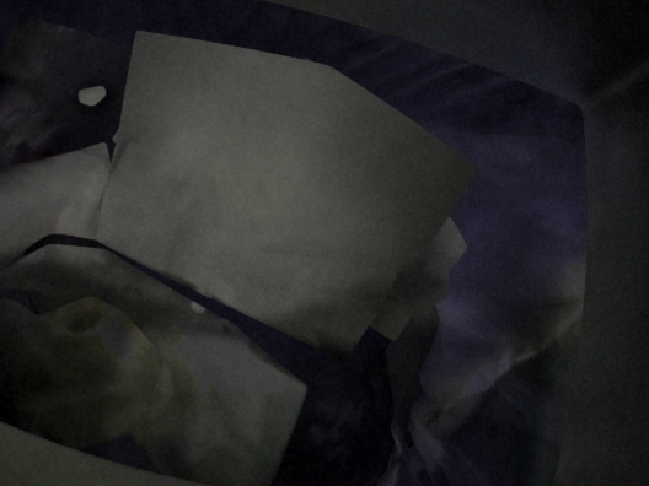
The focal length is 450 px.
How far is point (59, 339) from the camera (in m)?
0.21
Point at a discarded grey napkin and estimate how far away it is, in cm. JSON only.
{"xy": [248, 405], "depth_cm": 20.3}
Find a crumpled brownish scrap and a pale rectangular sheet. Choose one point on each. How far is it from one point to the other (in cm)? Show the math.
Crumpled brownish scrap: pixel (86, 357), depth ≈ 20.9 cm
Pale rectangular sheet: pixel (290, 145), depth ≈ 22.5 cm
Offset in the image plane ≈ 15.4 cm
Depth offset = 22.5 - 20.9 = 1.6 cm
Straight-line distance = √(offset in the image plane² + depth offset²) = √(15.4² + 1.6²) = 15.5 cm
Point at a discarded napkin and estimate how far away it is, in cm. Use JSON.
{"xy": [38, 201], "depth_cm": 20.3}
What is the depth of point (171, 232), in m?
0.21
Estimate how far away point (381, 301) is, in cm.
20.7
